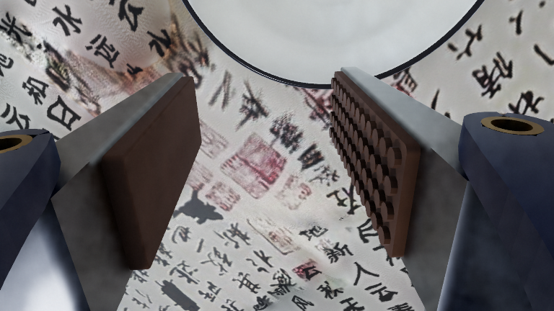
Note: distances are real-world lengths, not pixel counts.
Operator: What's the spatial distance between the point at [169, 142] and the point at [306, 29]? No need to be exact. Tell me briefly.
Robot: Just about 0.11 m.
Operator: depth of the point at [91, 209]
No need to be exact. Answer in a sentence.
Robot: I'd say 0.04 m.
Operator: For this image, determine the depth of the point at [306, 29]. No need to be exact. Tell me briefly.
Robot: 0.16 m or so.
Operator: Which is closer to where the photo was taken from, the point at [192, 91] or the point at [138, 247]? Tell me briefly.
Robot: The point at [138, 247].
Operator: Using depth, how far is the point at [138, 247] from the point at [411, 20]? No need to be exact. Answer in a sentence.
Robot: My estimate is 0.13 m.
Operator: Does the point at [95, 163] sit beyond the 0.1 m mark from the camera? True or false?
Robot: false
